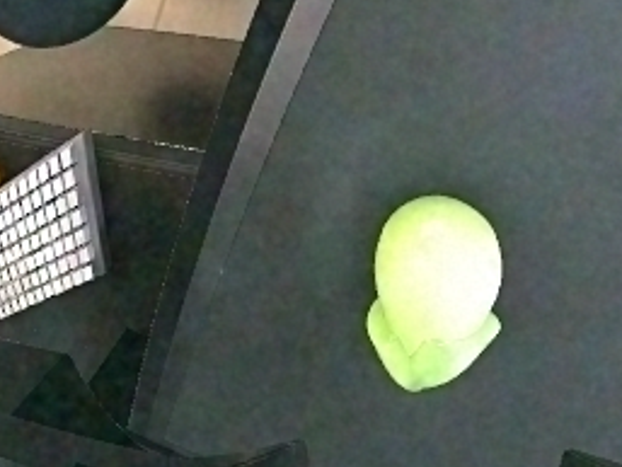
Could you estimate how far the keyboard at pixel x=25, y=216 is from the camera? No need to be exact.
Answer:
Approximately 21 inches.
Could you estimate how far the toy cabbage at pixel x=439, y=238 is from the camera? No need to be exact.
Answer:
Approximately 7 inches.
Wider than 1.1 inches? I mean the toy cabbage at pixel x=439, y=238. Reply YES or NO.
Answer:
YES
